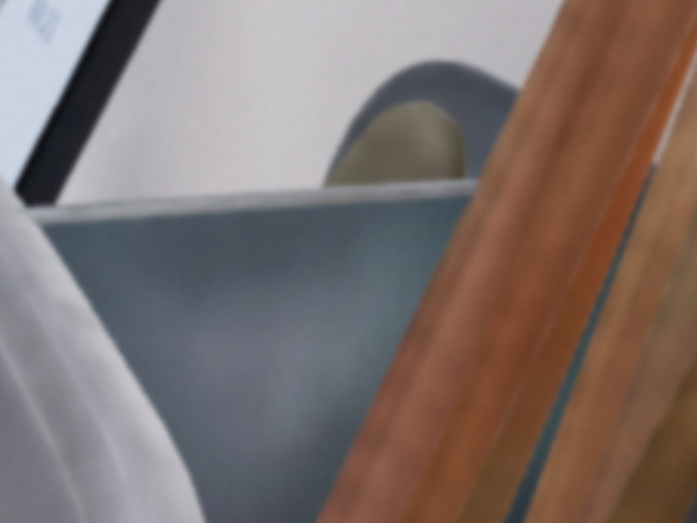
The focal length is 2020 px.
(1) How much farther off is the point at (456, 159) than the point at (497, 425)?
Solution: Something like 4.4 cm.
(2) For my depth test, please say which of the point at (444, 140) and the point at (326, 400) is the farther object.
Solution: The point at (444, 140) sits farther back.
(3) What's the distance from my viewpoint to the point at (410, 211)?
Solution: About 19.9 cm.
